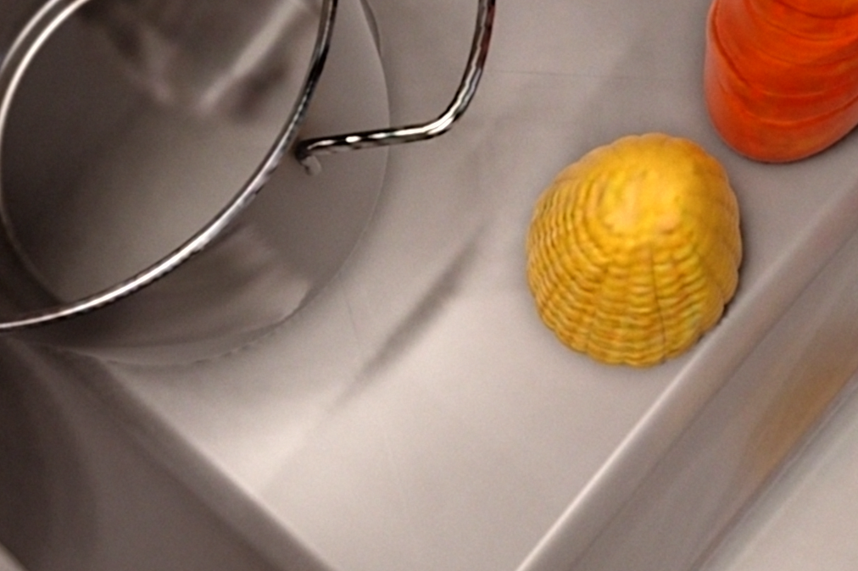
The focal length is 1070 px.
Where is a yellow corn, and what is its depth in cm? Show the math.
Pixel: (622, 224)
Endpoints: (527, 259), (740, 244)
Apparent size = √((740 − 527)² + (259 − 244)²) = 214 px
Real size ≈ 3.4 cm
Distance = focal length × real size / apparent size = 1070 × 3.4 / 214 = 17.0 cm
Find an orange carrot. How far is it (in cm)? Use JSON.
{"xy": [766, 82], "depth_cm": 15.9}
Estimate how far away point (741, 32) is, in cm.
15.5
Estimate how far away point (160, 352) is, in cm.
17.7
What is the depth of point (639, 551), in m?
0.144
